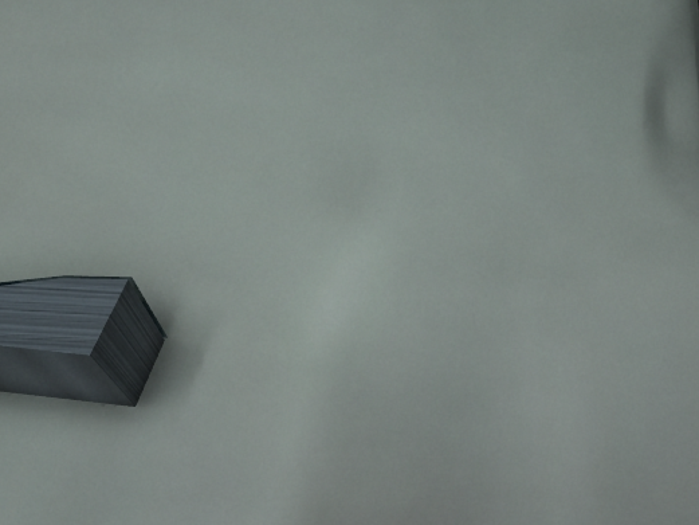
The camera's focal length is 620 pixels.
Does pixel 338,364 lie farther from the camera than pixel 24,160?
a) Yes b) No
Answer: b) No
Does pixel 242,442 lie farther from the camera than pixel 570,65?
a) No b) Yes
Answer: a) No
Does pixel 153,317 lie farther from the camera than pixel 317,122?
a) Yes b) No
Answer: b) No
